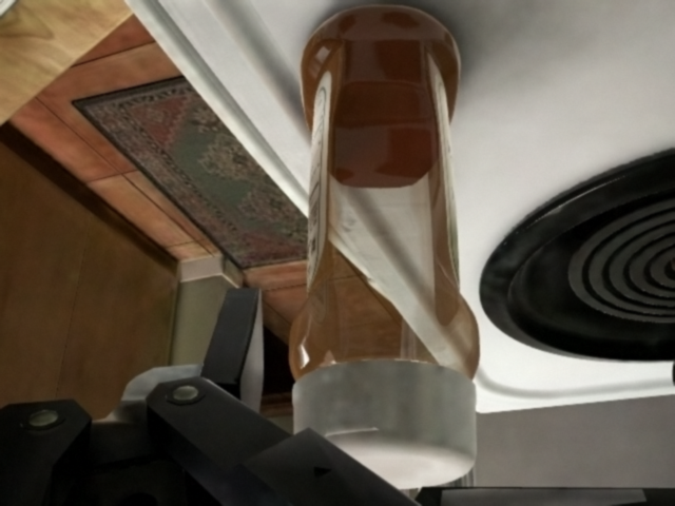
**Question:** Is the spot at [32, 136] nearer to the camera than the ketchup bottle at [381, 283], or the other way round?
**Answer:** The ketchup bottle at [381, 283].

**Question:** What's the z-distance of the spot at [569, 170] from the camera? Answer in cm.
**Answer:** 34.3 centimeters.

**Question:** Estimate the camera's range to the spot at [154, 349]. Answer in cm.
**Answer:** 205.3 centimeters.

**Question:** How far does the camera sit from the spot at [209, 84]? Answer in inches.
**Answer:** 15.1 inches.

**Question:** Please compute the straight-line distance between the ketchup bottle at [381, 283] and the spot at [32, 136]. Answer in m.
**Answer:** 1.716 meters.

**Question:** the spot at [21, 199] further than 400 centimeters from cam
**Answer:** Nope.

